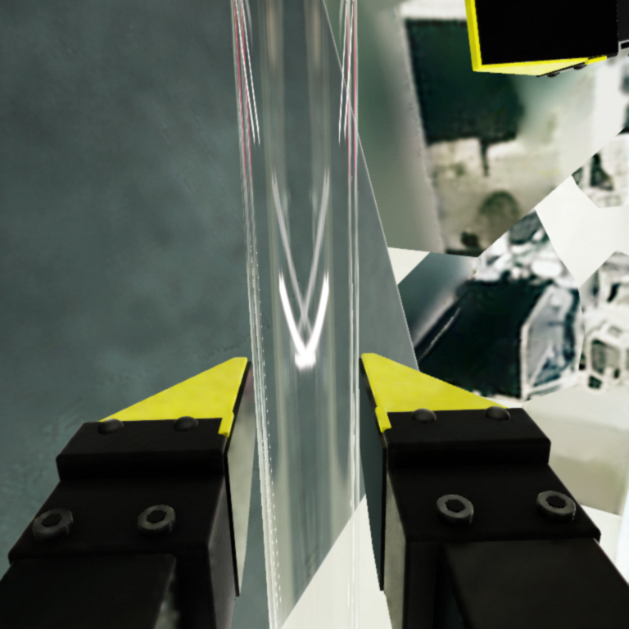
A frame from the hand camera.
Q: Could you estimate how far the clear test tube near (300,82) is from the camera? In inches, please.
A: Approximately 3.1 in
Q: What's the difference between how far pixel (47,35) is and how far pixel (250,421) is from the camera? In inches, please.
A: Approximately 5.4 in
Q: Identify whichever of pixel (251,472) and pixel (73,288) lies farther from the camera.
A: Pixel (73,288)
Q: Looking from the camera, how much further away is pixel (0,492) than pixel (399,613)? In inches, please.
A: Approximately 6.9 in
Q: Checking: how far is pixel (242,588) from my camera right now? In inches, please.
A: Approximately 14.8 in
Q: Distance, pixel (251,472) to the clear test tube near (300,82)? In inches, please.
A: Approximately 2.8 in
